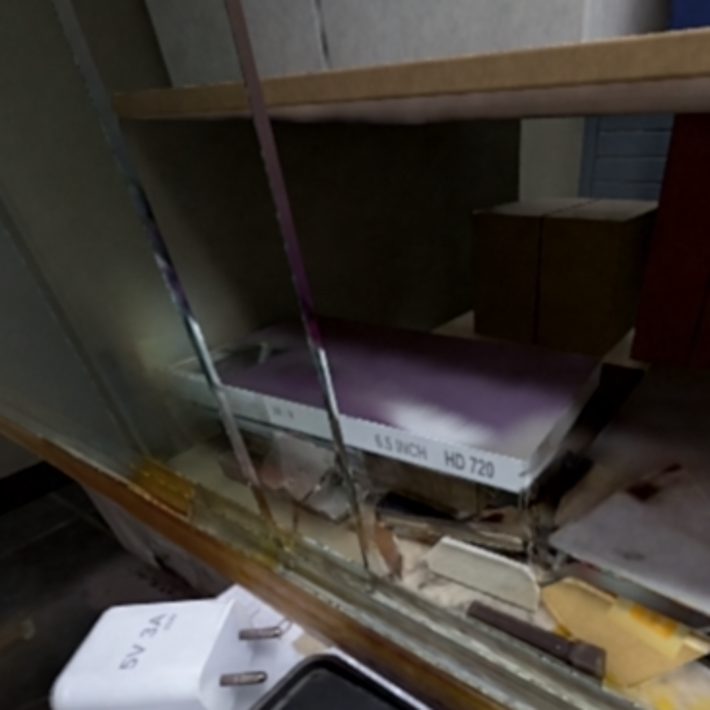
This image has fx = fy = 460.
Identify whichever of the point at column 235, row 573 and the white phone charger near column 119, row 681 lies farther from the camera. Answer in JSON.
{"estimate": "point at column 235, row 573"}

Identify whichever of the point at column 561, row 284 and the flat purple screen box near column 414, row 416 lies farther from the camera. Answer in JSON.
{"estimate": "point at column 561, row 284"}

Identify whichever of the point at column 495, row 218 and the point at column 501, row 6 lies farther from the camera. Answer in JSON.
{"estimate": "point at column 495, row 218"}

Identify whichever of the point at column 518, row 487 and the point at column 311, row 633 lies farther from the camera. Answer in JSON.
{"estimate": "point at column 311, row 633"}

What depth would a depth sensor at the camera report for the point at column 427, row 74 (cm)? Answer in JSON.
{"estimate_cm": 15.9}

